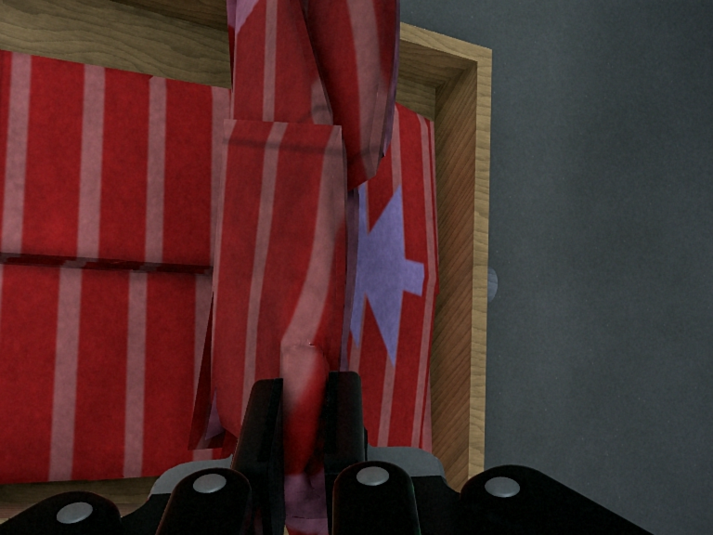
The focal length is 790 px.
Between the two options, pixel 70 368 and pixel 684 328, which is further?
pixel 684 328

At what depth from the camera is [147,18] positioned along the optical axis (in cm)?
32.5

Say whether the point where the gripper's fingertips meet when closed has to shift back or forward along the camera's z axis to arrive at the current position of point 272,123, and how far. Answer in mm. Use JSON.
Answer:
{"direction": "forward", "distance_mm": 30}

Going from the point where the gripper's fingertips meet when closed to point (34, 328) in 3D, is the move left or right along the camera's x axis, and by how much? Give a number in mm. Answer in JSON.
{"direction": "left", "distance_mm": 105}

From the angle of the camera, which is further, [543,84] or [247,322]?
[543,84]

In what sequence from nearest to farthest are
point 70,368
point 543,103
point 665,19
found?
point 70,368 → point 543,103 → point 665,19

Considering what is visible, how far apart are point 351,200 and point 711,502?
36.0 centimetres

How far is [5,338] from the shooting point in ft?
0.905

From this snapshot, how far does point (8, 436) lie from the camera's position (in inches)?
10.73

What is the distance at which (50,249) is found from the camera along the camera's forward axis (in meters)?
0.287

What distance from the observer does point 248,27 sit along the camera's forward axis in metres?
0.222

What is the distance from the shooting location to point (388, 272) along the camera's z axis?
12.69 inches

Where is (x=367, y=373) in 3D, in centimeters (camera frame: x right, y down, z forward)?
(0.4, 4.2, 31.0)

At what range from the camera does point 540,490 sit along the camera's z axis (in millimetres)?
110

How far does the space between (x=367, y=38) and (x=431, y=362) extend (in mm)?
206

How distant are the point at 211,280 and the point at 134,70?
0.091 meters

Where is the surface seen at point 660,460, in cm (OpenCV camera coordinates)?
(16.5, 10.4, 42.8)

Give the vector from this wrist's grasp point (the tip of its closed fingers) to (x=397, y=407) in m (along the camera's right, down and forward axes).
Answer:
(0.027, 0.026, 0.165)

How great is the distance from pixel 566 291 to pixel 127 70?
242 millimetres

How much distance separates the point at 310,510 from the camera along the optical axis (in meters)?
0.149

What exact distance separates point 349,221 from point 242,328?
0.141 ft

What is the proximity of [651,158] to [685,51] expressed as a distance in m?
0.081

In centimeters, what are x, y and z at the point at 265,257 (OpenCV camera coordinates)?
(-2.2, -0.2, 19.1)

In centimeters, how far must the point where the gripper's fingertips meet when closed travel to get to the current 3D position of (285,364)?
1.4

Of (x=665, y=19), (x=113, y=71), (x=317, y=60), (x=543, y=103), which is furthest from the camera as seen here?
(x=665, y=19)

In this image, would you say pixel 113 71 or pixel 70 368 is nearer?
pixel 70 368

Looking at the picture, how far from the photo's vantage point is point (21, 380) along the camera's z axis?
0.277 metres
